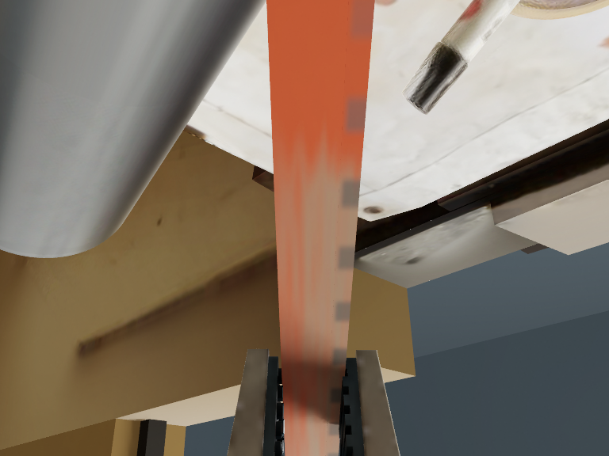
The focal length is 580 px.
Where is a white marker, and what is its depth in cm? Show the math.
Position in the image: (426, 80)
Edge pixels: (444, 36), (473, 58)
Size in the image = sqrt((473 - 444)**2 + (58 - 36)**2) = 36 px
Physical size ~ 1.5 cm
Depth = focal length * physical size / size in the image = 580 * 1.5 / 36 = 24.2 cm
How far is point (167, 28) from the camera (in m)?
0.177
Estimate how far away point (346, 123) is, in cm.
7.7
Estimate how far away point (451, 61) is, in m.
0.227
